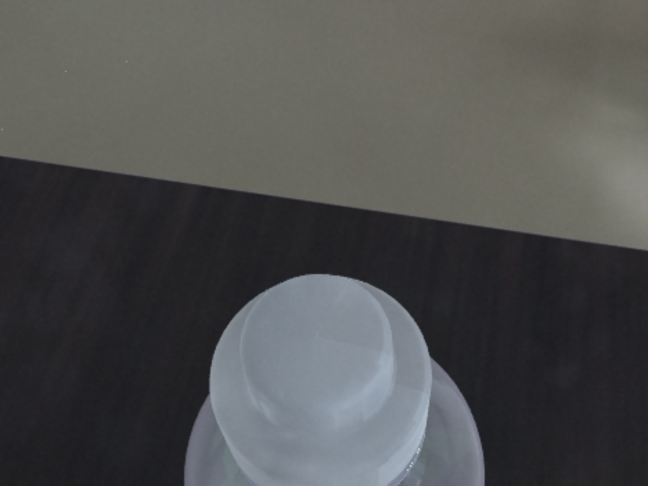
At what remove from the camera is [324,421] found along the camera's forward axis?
0.448 feet

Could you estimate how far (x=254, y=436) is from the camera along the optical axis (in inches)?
5.67

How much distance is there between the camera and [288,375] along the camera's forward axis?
135 millimetres

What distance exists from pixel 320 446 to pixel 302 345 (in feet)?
0.06

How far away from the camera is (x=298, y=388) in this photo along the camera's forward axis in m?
0.13

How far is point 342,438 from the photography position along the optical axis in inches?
5.60

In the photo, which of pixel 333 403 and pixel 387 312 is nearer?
pixel 333 403

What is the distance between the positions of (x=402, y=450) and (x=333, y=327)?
2.6 cm

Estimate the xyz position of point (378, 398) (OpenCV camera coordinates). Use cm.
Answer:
(0.9, 2.6, 14.1)

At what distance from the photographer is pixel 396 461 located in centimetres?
14.7

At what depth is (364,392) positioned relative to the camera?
0.13m

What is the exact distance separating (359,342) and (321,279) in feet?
0.04

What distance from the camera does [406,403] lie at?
5.72 inches

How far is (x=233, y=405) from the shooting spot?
0.15m

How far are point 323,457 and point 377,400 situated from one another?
1.3 centimetres

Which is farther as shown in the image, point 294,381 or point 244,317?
point 244,317

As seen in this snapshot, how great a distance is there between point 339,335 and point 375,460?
0.02 metres

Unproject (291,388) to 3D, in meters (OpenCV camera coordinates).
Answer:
(-0.005, 0.023, 0.134)

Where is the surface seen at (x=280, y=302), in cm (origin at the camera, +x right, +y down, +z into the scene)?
(-0.7, 1.0, 14.2)
